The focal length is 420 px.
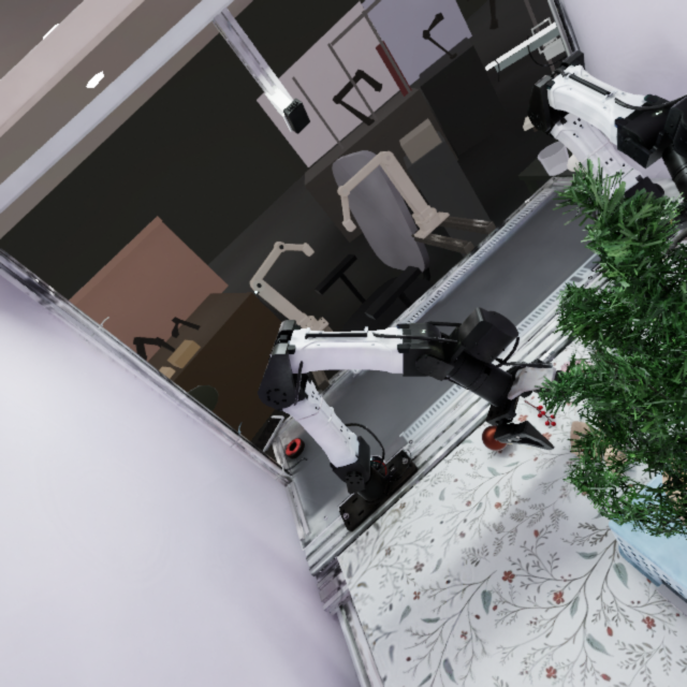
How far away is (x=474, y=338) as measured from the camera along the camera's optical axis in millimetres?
636

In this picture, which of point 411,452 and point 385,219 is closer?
point 411,452

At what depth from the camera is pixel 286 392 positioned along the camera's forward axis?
2.295 ft

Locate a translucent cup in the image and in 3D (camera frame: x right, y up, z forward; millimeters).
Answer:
(553, 157), at (640, 568, 1288)

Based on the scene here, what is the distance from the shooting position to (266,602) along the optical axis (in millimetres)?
706

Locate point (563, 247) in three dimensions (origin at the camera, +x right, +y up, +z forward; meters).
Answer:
(0.565, 0.247, 1.087)

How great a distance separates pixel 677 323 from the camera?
29.3cm

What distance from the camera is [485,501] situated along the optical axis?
2.503 feet

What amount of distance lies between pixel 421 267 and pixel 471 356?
1197 millimetres

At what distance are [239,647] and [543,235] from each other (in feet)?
3.81

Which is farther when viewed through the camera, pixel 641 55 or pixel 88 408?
pixel 641 55

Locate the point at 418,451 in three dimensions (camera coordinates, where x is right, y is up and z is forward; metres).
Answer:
(0.166, -0.240, 0.942)

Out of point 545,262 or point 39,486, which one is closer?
point 39,486

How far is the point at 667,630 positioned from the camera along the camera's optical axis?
509 mm

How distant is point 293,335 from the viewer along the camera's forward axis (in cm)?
68.7

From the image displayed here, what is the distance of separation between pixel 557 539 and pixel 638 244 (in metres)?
0.54

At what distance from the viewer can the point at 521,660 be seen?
0.58m

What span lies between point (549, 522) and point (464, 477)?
0.18 m
